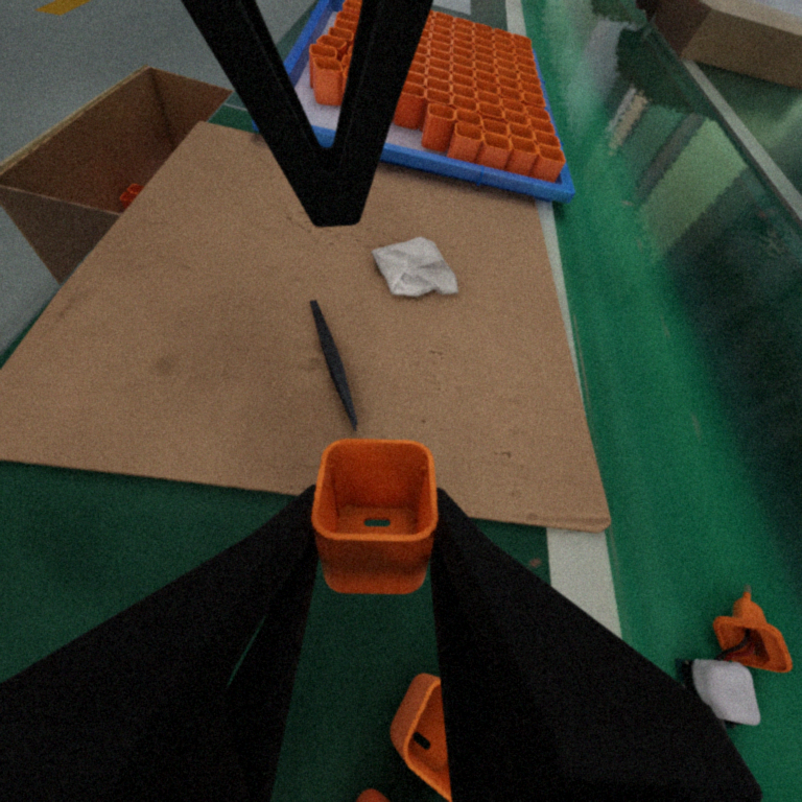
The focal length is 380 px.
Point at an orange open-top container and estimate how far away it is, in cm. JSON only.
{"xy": [402, 482], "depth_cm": 12.6}
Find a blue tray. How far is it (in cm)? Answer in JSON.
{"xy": [394, 152], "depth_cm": 40.6}
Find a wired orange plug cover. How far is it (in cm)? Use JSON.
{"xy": [731, 634], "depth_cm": 22.3}
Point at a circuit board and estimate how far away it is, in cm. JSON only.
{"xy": [739, 696], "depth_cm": 19.6}
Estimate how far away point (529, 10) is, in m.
0.93
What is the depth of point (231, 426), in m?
0.23
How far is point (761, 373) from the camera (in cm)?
37.5
